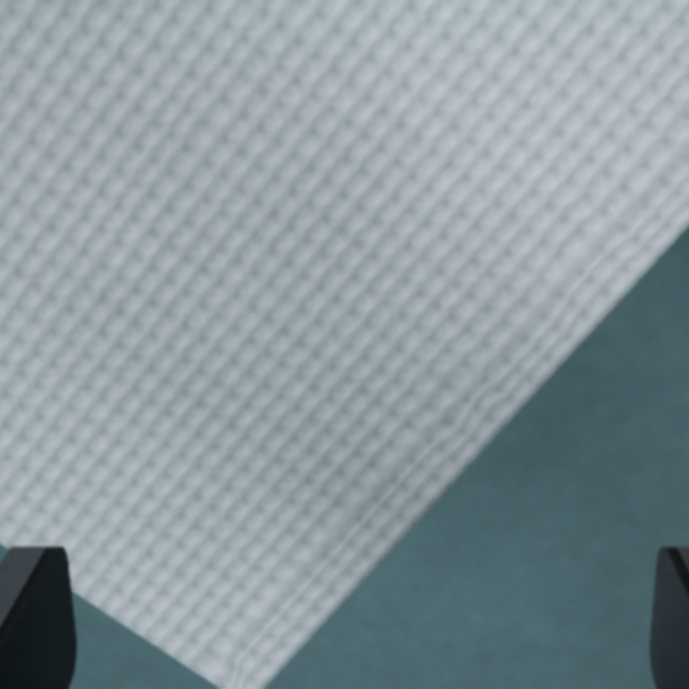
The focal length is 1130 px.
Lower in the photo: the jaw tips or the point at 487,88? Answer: The jaw tips are lower in the photo.
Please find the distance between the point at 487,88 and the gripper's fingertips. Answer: Around 279 mm to the point at 487,88.
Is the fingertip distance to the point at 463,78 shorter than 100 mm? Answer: No
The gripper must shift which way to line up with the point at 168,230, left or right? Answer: Left, judging by the image.
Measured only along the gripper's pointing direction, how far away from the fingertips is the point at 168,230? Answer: That'd be 272 mm.
